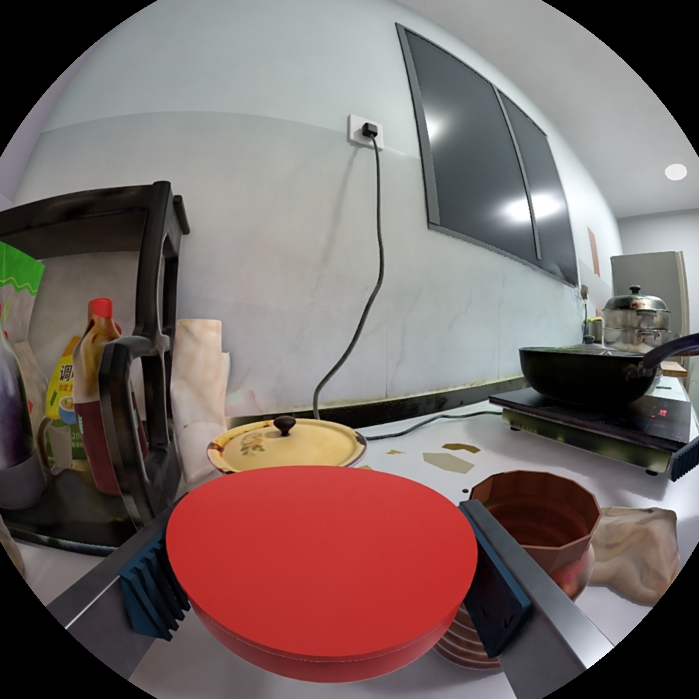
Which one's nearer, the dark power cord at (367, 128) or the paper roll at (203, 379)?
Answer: paper roll
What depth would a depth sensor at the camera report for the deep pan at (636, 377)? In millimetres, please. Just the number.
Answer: 240
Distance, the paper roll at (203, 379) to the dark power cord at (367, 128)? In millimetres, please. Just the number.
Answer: 579
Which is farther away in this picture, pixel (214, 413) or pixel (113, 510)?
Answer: pixel (214, 413)
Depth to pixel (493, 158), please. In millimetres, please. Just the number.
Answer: 704
